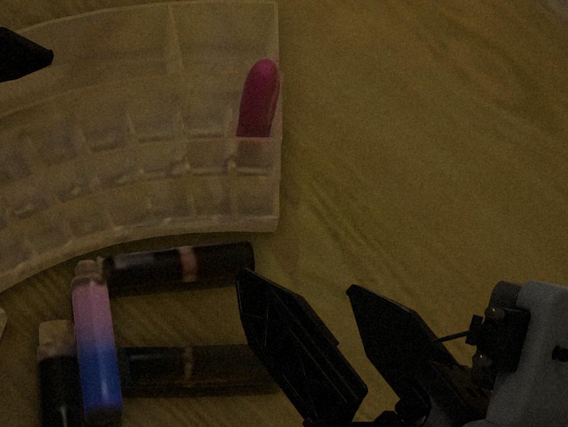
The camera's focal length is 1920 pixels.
From the look of it, the point at 127,21 is 104 cm from the camera.
The estimated depth of the black lipstick at 159,373 from the camera is 95 cm.
Seen from the camera, the pink blue lipstick at 100,322 lies at a depth of 96 cm.
The distance between the lens and the point at 191,217 is 100 cm.
In this image, the depth of the point at 145,237 is roughly 101 cm.
The point at 132,89 appears at a camera distance of 101 cm.
